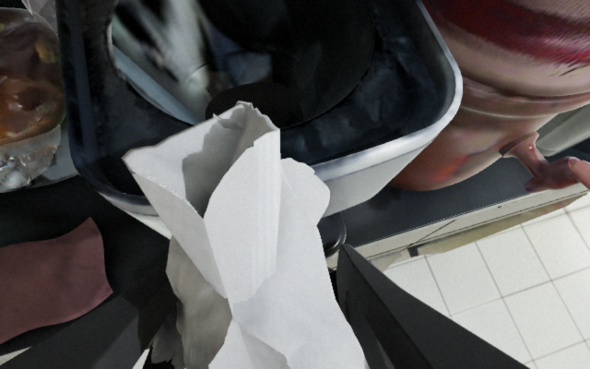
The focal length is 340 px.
Question: Distance between end-effector fingertips and the pink sponge cloth at (69, 274)? Use centimetres. Number only.
Answer: 30.6

